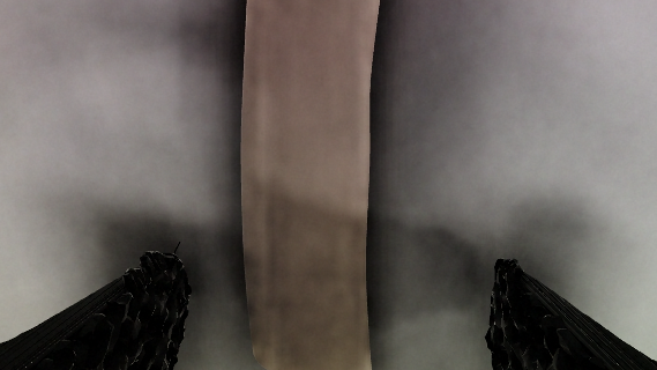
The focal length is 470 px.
Find the depth of the spot at 260,328.
A. 9.6 cm
B. 17.1 cm
Answer:
A
Find the depth of the spot at 266,58.
A. 14.6 cm
B. 29.3 cm
C. 7.3 cm
D. 58.6 cm
Answer:
C
Find the depth of the spot at 568,165.
A. 15.2 cm
B. 9.1 cm
C. 3.2 cm
D. 5.4 cm
Answer:
B
